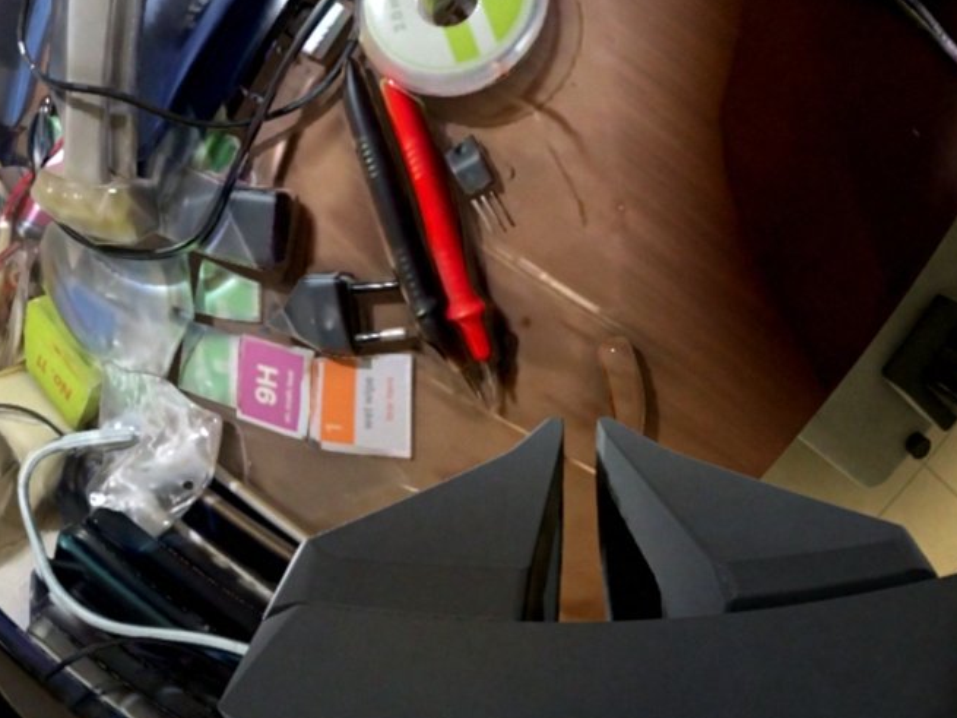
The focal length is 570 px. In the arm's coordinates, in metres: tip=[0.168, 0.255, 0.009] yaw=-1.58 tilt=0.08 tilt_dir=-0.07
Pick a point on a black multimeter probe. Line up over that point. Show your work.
Black multimeter probe: pixel (396, 225)
Spot straight below the gripper: (568, 328)
Offset right in the picture ≈ -0.054 m
Offset up in the picture ≈ 0.038 m
Picture right, in the arm's axes = (cos(yaw), sin(yaw)) = (cos(-1.58), sin(-1.58)) = (-0.009, -1.000)
Picture up, in the arm's axes = (-sin(yaw), cos(yaw)) = (1.000, -0.009)
Move = offset right * picture right + offset up * picture up = -0.054 * (-0.009, -1.000) + 0.038 * (1.000, -0.009) = (0.038, 0.054) m
New position = tip + move = (0.168, 0.255) + (0.038, 0.054) = (0.206, 0.309) m
Distance to move = sqrt(0.038^2 + 0.054^2) = 0.066 m
Lined up to begin with (within 0.02 m)? 0.066 >= 0.02, so no
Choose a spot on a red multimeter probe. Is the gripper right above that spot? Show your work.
Red multimeter probe: pixel (430, 195)
Spot straight below the gripper: (568, 328)
Offset right in the picture ≈ -0.043 m
Offset up in the picture ≈ 0.047 m
Picture right, in the arm's axes = (cos(yaw), sin(yaw)) = (cos(-1.58), sin(-1.58)) = (-0.009, -1.000)
Picture up, in the arm's axes = (-sin(yaw), cos(yaw)) = (1.000, -0.009)
Move = offset right * picture right + offset up * picture up = -0.043 * (-0.009, -1.000) + 0.047 * (1.000, -0.009) = (0.047, 0.043) m
New position = tip + move = (0.168, 0.255) + (0.047, 0.043) = (0.215, 0.298) m
Distance to move = sqrt(0.047^2 + 0.043^2) = 0.064 m
Lined up (within 0.02 m)? 0.064 >= 0.02, so no
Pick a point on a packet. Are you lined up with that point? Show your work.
Packet: pixel (209, 351)
Spot straight below the gripper: (568, 328)
Offset right in the picture ≈ -0.140 m
Offset up in the picture ≈ -0.008 m
Picture right, in the arm's axes = (cos(yaw), sin(yaw)) = (cos(-1.58), sin(-1.58)) = (-0.009, -1.000)
Picture up, in the arm's axes = (-sin(yaw), cos(yaw)) = (1.000, -0.009)
Move = offset right * picture right + offset up * picture up = -0.140 * (-0.009, -1.000) + (-0.008) * (1.000, -0.009) = (-0.007, 0.140) m
New position = tip + move = (0.168, 0.255) + (-0.007, 0.140) = (0.161, 0.395) m
Distance to move = sqrt((-0.007)^2 + 0.140^2) = 0.140 m
Lined up (within 0.02 m)? 0.140 >= 0.02, so no
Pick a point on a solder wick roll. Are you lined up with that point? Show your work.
Solder wick roll: pixel (465, 38)
Spot straight below the gripper: (568, 328)
Offset right in the picture ≈ -0.032 m
Offset up in the picture ≈ 0.095 m
Picture right, in the arm's axes = (cos(yaw), sin(yaw)) = (cos(-1.58), sin(-1.58)) = (-0.009, -1.000)
Picture up, in the arm's axes = (-sin(yaw), cos(yaw)) = (1.000, -0.009)
Move = offset right * picture right + offset up * picture up = -0.032 * (-0.009, -1.000) + 0.095 * (1.000, -0.009) = (0.095, 0.031) m
New position = tip + move = (0.168, 0.255) + (0.095, 0.031) = (0.263, 0.286) m
Distance to move = sqrt(0.095^2 + 0.031^2) = 0.100 m
Lined up (within 0.02 m)? 0.100 >= 0.02, so no
